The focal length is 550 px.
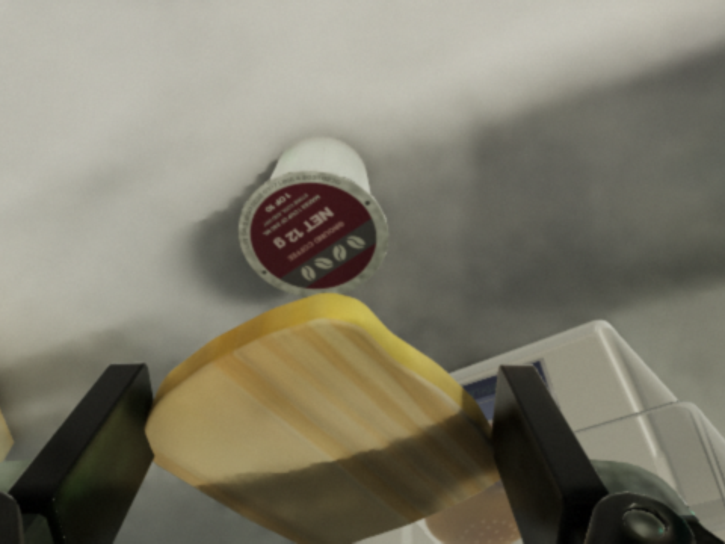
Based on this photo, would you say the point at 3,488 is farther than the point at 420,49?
No

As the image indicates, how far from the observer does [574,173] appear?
21.9 centimetres

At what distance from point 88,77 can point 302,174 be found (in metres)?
0.094

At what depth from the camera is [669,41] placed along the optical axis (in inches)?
7.47

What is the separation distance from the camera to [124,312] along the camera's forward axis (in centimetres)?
26.1

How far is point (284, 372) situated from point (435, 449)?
1.47 inches

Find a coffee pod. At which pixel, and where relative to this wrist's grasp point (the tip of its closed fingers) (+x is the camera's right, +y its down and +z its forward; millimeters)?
(339,222), offset (1, -41, 58)

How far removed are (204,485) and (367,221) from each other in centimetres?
9.4

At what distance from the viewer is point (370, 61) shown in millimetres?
193

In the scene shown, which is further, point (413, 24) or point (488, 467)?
point (413, 24)

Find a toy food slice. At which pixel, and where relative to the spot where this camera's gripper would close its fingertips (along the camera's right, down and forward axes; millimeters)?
(246, 411), offset (-14, 2, -17)

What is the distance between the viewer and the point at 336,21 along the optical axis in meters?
0.186

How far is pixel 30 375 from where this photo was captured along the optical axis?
0.286 meters

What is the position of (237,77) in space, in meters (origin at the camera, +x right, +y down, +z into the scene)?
(-0.045, -0.070, 0.196)

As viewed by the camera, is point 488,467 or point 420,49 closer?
point 488,467

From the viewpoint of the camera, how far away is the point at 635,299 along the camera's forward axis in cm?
25.7

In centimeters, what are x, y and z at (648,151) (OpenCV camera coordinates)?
(11.1, -4.7, 21.4)

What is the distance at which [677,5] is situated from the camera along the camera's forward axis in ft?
0.601

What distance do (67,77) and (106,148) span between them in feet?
0.092
